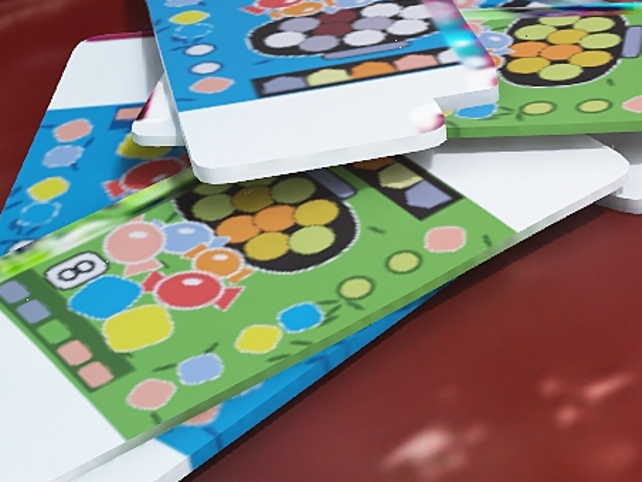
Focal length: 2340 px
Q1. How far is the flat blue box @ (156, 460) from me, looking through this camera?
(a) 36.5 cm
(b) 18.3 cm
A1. a

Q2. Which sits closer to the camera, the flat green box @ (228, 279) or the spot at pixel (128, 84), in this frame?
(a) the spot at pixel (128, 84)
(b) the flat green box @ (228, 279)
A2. b

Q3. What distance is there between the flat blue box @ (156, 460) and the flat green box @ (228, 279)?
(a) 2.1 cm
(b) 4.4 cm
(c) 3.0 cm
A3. b

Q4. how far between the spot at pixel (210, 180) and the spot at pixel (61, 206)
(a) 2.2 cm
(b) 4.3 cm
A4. b

